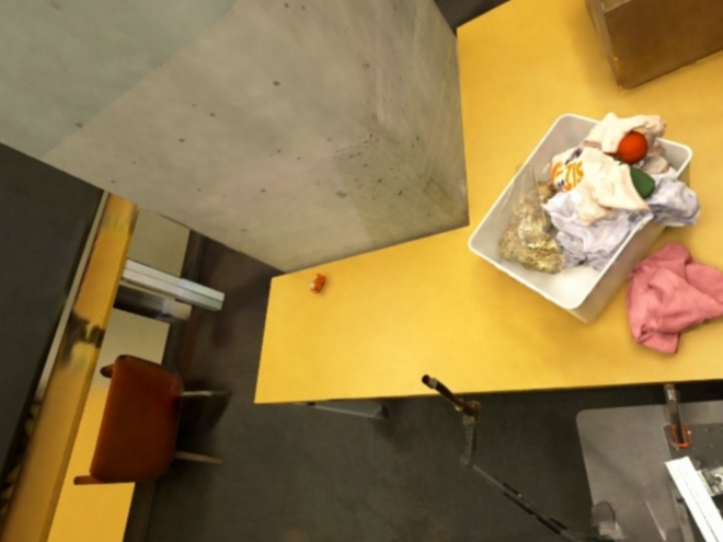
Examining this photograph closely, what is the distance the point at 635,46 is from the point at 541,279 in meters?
0.569

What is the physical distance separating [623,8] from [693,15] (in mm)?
159

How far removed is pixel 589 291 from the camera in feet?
2.797

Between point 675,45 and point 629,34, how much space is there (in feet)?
0.399

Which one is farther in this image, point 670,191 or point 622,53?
point 622,53

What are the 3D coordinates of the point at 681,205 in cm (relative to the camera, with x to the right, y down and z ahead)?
(60.1, -12.3, 81.0)

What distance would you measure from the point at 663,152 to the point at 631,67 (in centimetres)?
28.5

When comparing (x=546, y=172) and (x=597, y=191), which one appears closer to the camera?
(x=597, y=191)

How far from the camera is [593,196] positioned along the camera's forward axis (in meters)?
0.876

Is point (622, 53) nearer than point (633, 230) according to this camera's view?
No

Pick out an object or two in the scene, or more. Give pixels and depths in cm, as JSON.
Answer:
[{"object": "pink cloth", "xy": [677, 286], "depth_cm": 84.0}, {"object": "pale printed cloth", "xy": [587, 161], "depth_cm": 91.4}]

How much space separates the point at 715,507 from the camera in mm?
735

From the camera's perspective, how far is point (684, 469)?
2.537ft

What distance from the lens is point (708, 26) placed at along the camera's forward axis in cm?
93.9

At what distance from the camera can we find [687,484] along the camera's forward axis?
77.3 cm

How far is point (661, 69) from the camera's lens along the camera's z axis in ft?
3.409

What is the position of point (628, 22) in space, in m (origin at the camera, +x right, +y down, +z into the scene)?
(0.585, -0.537, 0.933)

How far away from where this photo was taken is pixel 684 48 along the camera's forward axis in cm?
98.7
